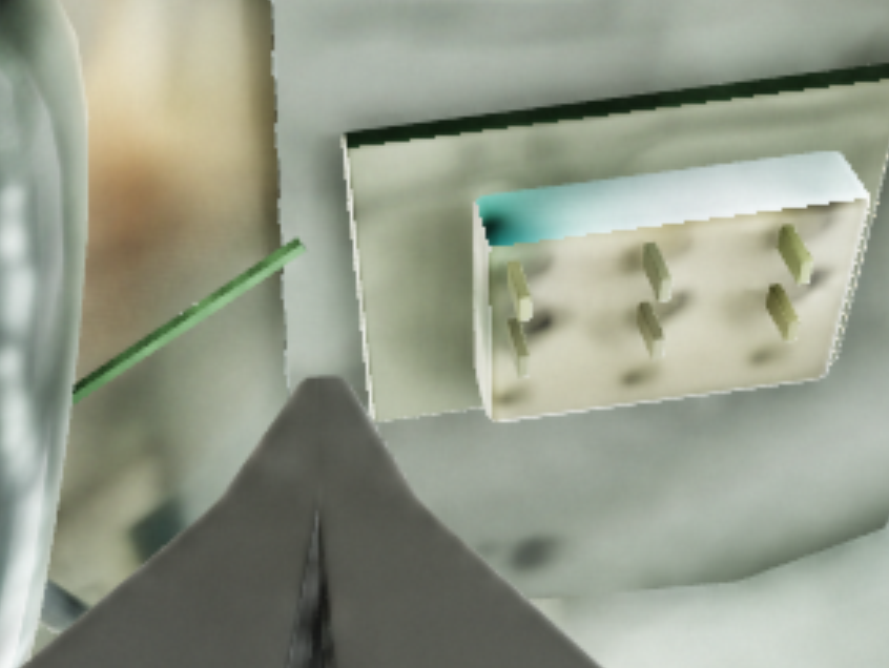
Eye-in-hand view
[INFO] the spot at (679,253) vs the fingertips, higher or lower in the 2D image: Higher.
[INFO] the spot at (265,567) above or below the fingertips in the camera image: Below.
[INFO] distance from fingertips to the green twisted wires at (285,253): 30 millimeters.
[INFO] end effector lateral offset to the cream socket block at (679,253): Right 44 millimeters.
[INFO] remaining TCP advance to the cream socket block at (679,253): 32 millimeters.
